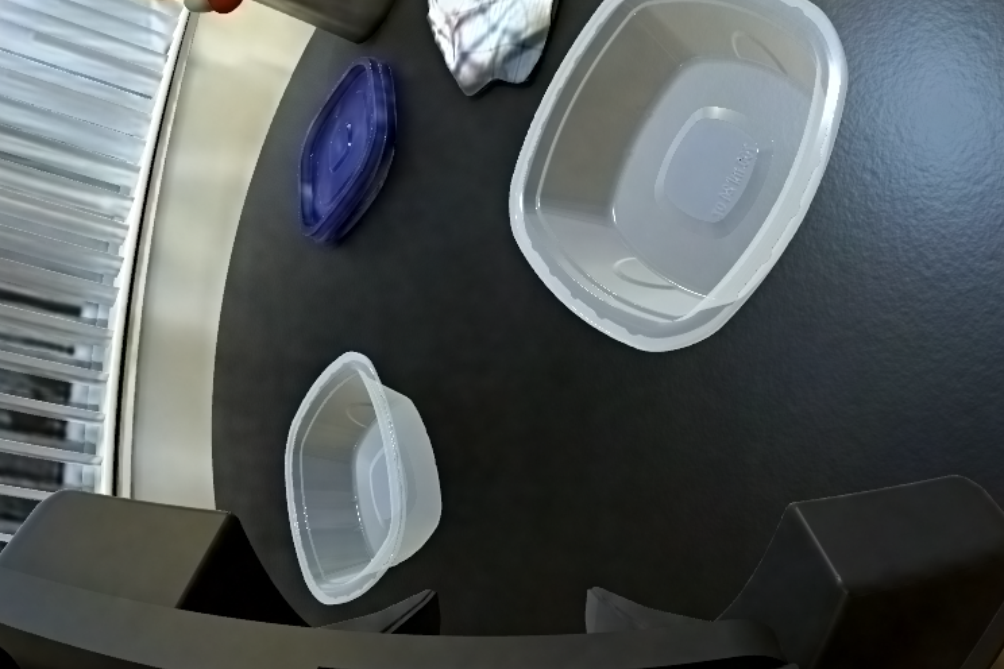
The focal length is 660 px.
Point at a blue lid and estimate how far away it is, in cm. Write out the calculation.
Location: (356, 144)
Endpoints: (312, 241), (373, 56)
Apparent size = sqrt((373 - 312)^2 + (241 - 56)^2) = 195 px
Real size: about 20.6 cm
Distance = focal length * real size / apparent size = 660 * 20.6 / 195 = 69.7 cm
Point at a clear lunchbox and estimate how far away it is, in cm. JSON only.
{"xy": [611, 165], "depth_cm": 38.6}
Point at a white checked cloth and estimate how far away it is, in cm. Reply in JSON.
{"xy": [509, 4], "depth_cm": 49.7}
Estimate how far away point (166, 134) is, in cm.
135.6
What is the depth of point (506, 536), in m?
0.39
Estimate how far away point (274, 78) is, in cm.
166.7
